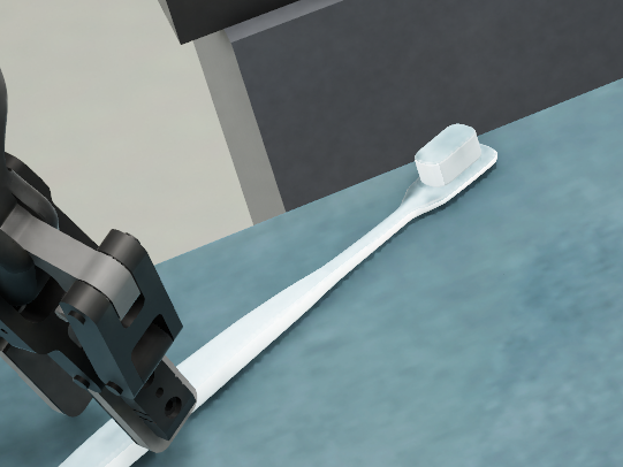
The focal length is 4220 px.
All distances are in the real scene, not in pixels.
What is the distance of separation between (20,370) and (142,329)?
8.5 centimetres

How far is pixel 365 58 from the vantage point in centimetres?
139.8

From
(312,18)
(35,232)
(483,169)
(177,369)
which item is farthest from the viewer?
(312,18)

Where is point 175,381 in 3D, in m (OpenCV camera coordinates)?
(-0.038, 0.041, 1.176)

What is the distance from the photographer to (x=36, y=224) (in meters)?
1.107

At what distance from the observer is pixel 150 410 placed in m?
1.171

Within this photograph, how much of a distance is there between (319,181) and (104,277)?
0.328 meters

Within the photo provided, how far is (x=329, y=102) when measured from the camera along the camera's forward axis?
1403mm

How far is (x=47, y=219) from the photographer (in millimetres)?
1107

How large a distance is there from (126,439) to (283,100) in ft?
0.748

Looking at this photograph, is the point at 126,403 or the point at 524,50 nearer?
the point at 126,403

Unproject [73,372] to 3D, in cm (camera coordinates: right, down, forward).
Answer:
(-6.5, 3.8, 115.6)

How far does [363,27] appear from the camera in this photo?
4.567 ft

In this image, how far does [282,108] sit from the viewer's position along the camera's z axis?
1.400 meters

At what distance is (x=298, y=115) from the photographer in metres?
1.403

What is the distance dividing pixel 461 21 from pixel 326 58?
47 mm

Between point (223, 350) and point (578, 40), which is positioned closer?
point (223, 350)
